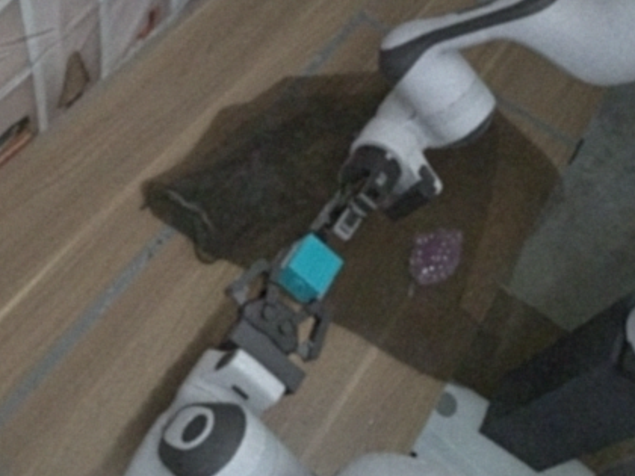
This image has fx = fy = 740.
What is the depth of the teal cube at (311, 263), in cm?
97.4
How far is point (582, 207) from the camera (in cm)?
177.2
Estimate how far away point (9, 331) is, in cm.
102.2
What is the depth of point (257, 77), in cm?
134.8
